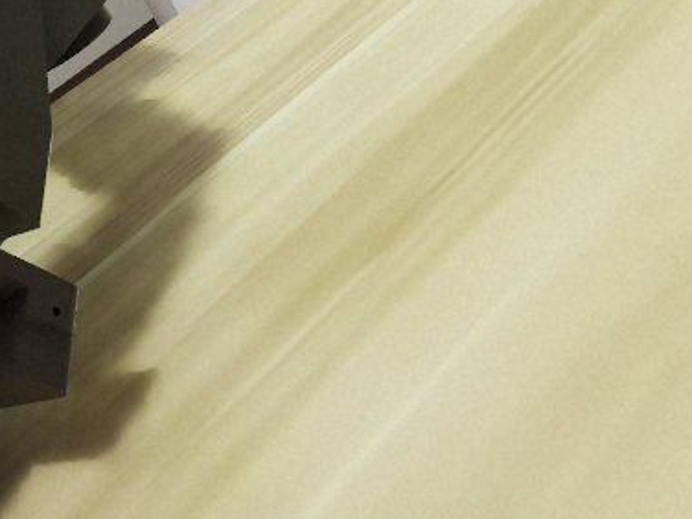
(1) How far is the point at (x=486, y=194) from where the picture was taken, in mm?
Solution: about 235 mm
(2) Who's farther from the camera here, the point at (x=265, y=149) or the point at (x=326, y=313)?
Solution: the point at (x=265, y=149)
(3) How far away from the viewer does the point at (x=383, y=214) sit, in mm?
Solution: about 249 mm
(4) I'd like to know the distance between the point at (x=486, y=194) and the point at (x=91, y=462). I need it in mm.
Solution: about 131 mm
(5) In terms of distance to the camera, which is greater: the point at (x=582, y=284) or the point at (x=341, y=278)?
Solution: the point at (x=341, y=278)
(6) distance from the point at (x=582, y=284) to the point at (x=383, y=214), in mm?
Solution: about 77 mm
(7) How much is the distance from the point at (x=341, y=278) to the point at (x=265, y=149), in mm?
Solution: about 112 mm
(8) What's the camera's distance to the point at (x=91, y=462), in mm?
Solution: about 208 mm
